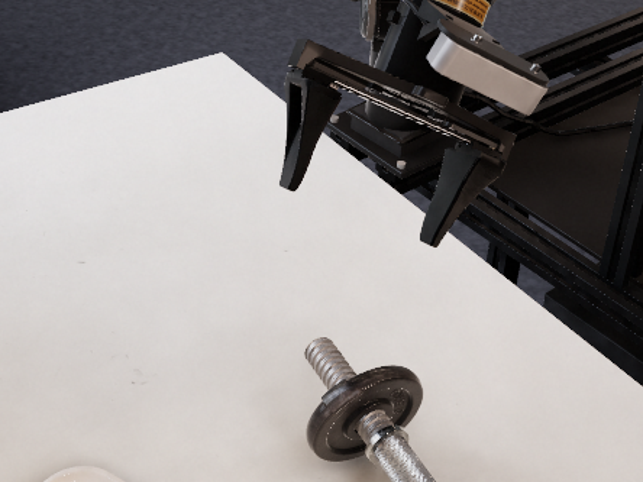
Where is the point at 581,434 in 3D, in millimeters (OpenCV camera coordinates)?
(207, 155, 967)

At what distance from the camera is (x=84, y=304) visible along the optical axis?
1.069 meters

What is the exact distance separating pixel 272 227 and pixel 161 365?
20.7 cm

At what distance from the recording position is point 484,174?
820 millimetres

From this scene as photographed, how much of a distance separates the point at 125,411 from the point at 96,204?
10.83 inches

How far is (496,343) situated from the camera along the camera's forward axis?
1049 millimetres

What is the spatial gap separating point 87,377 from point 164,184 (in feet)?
0.887

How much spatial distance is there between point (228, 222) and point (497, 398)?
32.4cm

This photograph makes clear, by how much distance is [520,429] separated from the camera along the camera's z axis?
97.0cm

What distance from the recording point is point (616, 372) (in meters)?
1.026

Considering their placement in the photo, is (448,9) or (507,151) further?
(507,151)

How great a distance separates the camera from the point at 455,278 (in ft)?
3.666

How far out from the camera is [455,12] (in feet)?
2.574

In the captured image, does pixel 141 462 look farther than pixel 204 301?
No

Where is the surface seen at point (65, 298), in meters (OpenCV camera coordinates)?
(-0.215, 0.049, 1.074)

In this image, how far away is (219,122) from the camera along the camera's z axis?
130.8 cm

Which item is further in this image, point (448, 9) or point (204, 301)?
point (204, 301)
